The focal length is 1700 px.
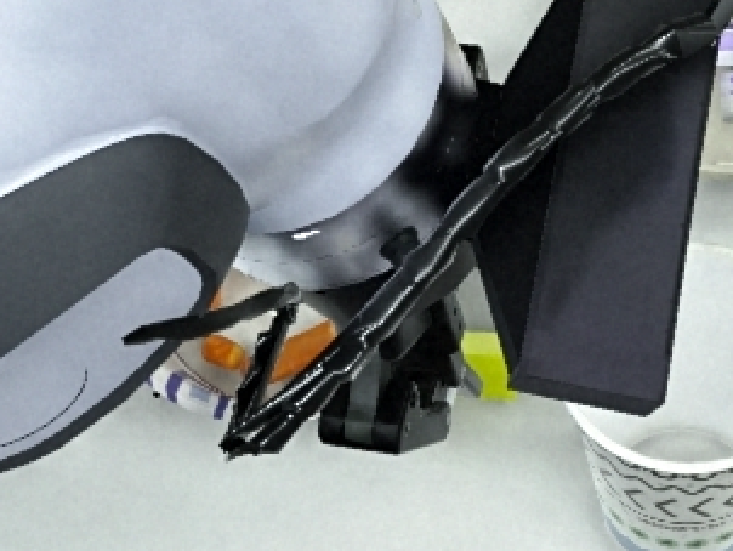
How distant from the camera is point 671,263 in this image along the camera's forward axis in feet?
1.431

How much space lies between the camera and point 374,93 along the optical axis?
38.7 centimetres

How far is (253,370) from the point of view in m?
0.427

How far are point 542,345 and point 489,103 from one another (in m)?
0.071

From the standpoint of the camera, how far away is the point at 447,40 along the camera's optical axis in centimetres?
42.4

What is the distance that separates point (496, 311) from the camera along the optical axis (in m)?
0.442

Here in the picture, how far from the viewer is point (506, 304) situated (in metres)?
0.435

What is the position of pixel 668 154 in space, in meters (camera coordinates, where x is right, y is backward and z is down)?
(0.079, -0.443, -0.032)

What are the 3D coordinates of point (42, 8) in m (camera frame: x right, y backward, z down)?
(-0.057, -0.304, -0.047)

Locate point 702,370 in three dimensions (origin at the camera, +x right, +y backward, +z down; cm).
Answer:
(12.5, -63.0, 3.5)

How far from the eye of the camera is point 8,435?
1.211 feet

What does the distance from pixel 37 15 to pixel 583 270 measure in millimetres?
177

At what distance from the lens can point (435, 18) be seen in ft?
1.351

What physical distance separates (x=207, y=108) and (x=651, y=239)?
0.470ft

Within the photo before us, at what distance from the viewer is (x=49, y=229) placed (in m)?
0.331
